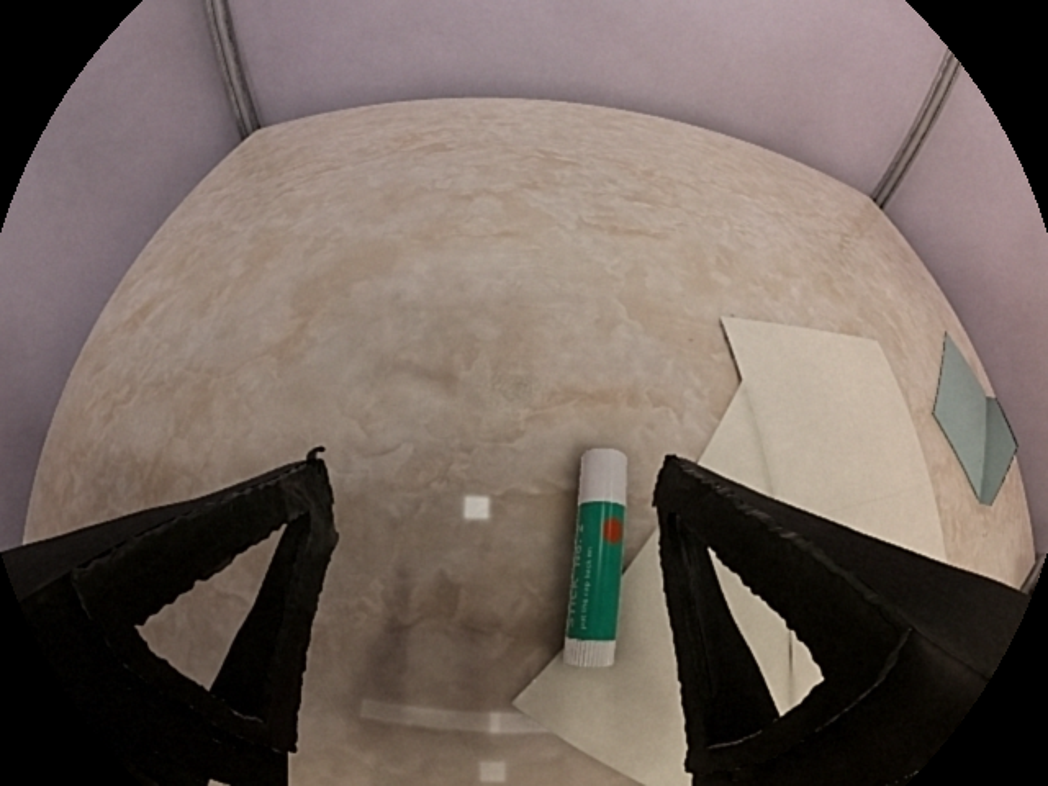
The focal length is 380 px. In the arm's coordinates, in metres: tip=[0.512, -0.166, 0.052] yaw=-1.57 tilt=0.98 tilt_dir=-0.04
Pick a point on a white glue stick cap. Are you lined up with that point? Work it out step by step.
White glue stick cap: at (606, 474)
Spot straight below the gripper: (495, 535)
Gap right in the picture ≈ 0.043 m
Gap up in the picture ≈ 0.022 m
Picture right, in the arm's axes = (cos(yaw), sin(yaw)) = (cos(-1.57), sin(-1.57)) = (0.001, -1.000)
Picture up, in the arm's axes = (-sin(yaw), cos(yaw)) = (1.000, 0.001)
Move = gap right · picture right + gap up · picture up = 0.043 · (0.001, -1.000) + 0.022 · (1.000, 0.001) = (0.022, -0.043) m
Goal = tip + move = (0.512, -0.166) + (0.022, -0.043) = (0.534, -0.209) m
Length of the move = √(0.022² + (-0.043)²) = 0.048 m
Lined up (within 0.02 m)? 0.048 ≥ 0.02, so no
